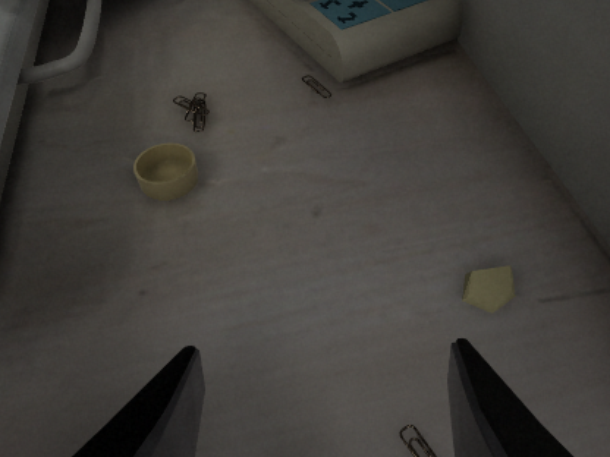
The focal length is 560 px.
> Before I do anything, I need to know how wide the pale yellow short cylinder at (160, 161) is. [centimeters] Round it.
Roughly 3 cm
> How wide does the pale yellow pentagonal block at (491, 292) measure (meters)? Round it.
Roughly 0.02 m
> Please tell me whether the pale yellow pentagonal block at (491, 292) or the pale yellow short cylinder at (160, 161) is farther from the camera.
The pale yellow short cylinder
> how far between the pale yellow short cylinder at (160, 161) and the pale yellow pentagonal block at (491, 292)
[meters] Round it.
Roughly 0.18 m
